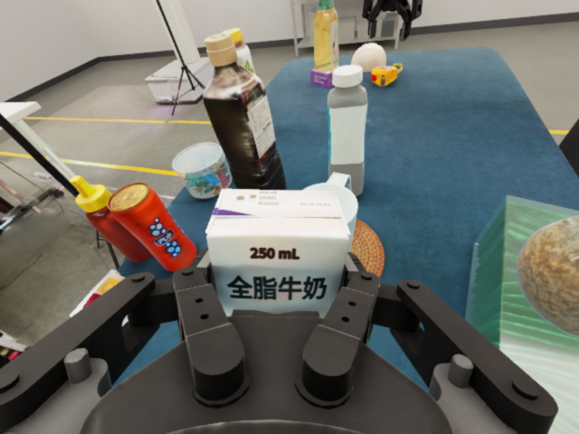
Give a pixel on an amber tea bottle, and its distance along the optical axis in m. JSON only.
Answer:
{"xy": [327, 50], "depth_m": 0.715}

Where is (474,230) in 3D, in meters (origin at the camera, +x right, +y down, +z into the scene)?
(0.273, 0.019, 0.373)

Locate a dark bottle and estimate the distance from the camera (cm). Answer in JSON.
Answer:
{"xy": [229, 110], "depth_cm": 30.4}

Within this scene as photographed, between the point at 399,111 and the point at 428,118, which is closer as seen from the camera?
the point at 428,118

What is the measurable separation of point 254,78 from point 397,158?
1.085 ft

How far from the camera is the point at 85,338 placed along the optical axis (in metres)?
0.073

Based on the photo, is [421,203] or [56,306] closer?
[421,203]

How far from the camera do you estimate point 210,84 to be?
30.2cm

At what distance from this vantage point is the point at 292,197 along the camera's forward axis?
0.444 feet

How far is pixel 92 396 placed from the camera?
64mm

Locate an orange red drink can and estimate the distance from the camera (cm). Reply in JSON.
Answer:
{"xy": [131, 203], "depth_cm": 30.5}

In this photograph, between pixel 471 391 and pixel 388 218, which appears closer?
pixel 471 391

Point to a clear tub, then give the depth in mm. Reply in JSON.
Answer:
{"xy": [219, 181], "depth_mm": 495}

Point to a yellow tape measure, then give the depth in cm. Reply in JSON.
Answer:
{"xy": [383, 73], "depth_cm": 69.8}

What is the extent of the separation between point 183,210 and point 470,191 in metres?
0.520

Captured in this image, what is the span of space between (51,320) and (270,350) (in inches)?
65.48

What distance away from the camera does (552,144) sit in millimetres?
469

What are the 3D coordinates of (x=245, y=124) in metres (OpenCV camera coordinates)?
(-0.054, -0.115, 0.312)

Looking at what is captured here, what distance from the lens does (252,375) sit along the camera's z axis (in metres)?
0.065

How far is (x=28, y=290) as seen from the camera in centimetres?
134.5

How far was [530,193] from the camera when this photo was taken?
401mm

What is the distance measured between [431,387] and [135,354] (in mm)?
103
